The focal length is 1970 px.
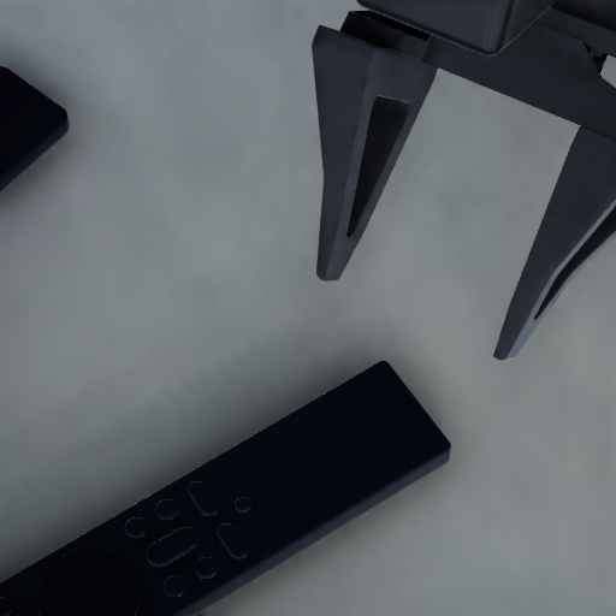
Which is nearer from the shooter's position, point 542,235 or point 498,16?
point 498,16

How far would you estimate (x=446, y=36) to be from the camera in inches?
19.38

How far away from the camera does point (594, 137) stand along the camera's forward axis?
0.548 meters

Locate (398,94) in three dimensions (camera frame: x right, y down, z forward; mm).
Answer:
(28, -66, 605)

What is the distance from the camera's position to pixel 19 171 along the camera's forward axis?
677 millimetres

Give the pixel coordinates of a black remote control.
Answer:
[220, 521]

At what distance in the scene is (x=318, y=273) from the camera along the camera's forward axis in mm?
605

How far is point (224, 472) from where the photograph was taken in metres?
0.607

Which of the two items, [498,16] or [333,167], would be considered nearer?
[498,16]

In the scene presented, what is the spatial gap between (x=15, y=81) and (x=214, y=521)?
0.187 m

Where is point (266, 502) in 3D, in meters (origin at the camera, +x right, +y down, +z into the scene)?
(-0.013, 0.059, 0.601)

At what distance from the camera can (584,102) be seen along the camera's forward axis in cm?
55.1

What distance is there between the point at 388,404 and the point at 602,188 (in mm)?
108

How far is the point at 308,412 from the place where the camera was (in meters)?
0.617

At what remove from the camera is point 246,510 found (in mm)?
599

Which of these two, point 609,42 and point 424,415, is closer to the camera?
point 609,42

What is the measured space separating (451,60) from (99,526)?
6.93 inches
